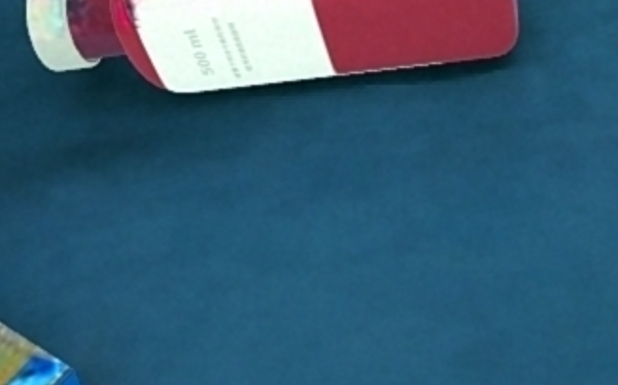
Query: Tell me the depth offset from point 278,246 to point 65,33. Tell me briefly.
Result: The depth gap between point 278,246 and the farther point 65,33 is 5.7 cm.
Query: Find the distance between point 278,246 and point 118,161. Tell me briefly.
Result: The distance of point 278,246 from point 118,161 is about 8.4 cm.
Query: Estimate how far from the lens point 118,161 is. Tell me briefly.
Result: The camera sees point 118,161 at a depth of 41.3 cm.
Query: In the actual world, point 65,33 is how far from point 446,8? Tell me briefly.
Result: The direct distance between point 65,33 and point 446,8 works out to 15.0 cm.
